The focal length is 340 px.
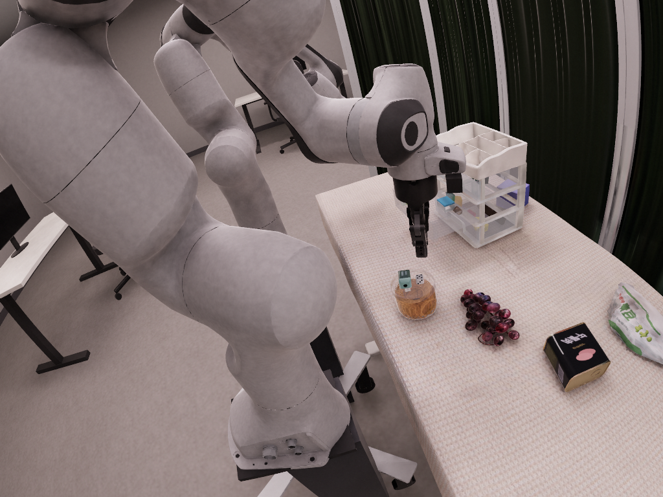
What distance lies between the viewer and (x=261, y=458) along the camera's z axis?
48.4cm

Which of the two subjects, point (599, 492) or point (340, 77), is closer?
point (599, 492)

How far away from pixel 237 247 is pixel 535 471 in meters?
0.507

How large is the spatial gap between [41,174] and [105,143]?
0.049 m

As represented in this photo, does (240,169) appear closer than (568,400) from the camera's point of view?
No

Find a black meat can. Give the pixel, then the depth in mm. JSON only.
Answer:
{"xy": [575, 369], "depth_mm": 424}

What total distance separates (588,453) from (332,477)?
1.522ft

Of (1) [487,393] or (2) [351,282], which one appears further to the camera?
(2) [351,282]

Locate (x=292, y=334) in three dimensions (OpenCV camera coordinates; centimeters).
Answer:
(-3.1, 6.9, 27.0)

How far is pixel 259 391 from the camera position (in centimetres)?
38.9

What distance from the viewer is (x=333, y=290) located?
297 mm

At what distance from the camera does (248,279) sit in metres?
0.266

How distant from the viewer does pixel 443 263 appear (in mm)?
783

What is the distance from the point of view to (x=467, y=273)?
0.736 meters

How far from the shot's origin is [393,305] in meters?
0.718

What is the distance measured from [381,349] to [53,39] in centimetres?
76.1

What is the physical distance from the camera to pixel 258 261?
27.1cm

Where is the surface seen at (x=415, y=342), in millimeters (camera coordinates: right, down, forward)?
(160, 180, 625)
